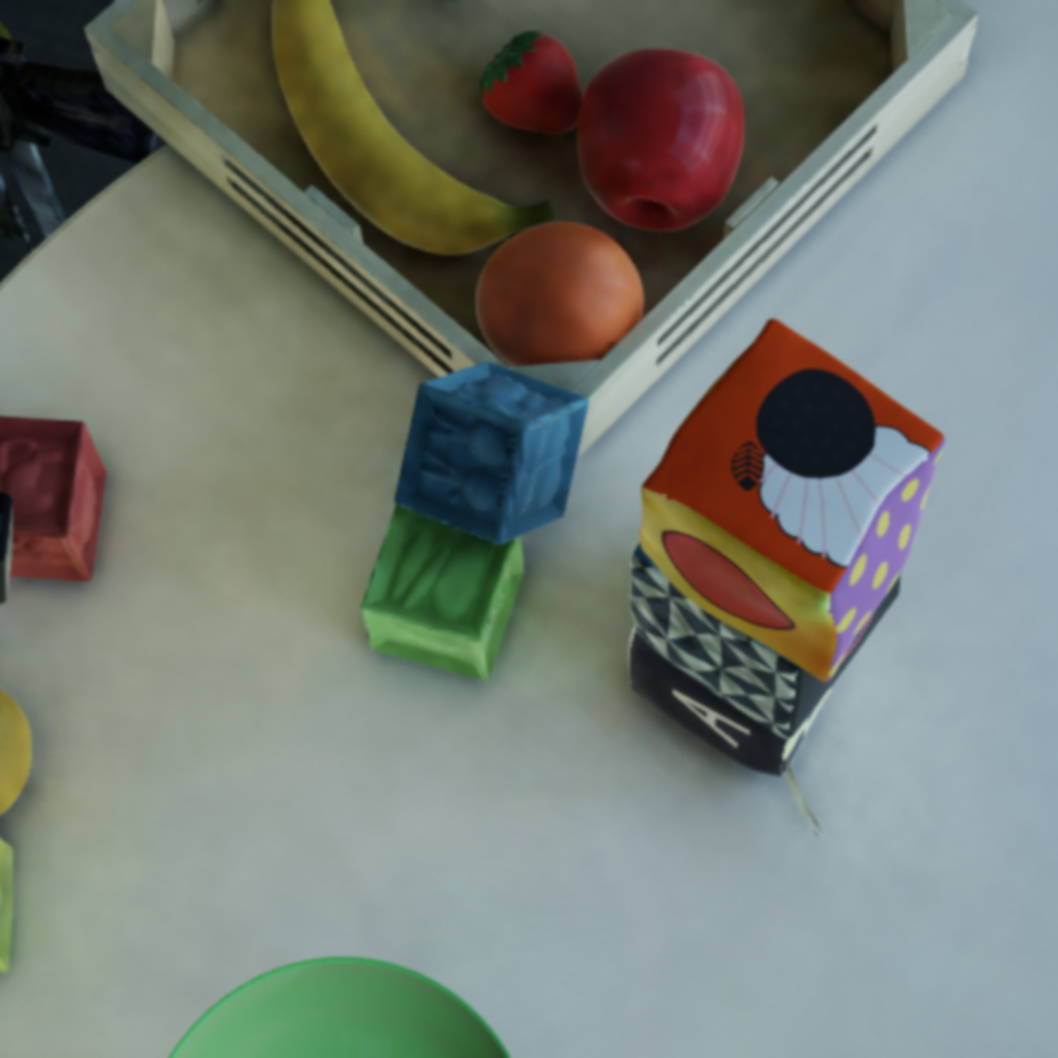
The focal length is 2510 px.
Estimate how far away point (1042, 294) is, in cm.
114.3
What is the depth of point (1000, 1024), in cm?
102.6
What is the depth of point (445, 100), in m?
1.190
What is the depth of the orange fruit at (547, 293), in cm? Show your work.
True size ≈ 7.2 cm
Endpoints: (475, 299), (640, 286)
Size in pixels = √((640 − 475)² + (299 − 286)²) = 166 px
Depth = focal length × true size ÷ size in pixels = 2510 × 7.2 ÷ 166 = 108.9 cm
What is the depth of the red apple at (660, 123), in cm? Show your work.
True size ≈ 8.2 cm
Endpoints: (660, 47), (660, 230)
Size in pixels = 230 − 47 = 183 px
Depth = focal length × true size ÷ size in pixels = 2510 × 8.2 ÷ 183 = 112.5 cm
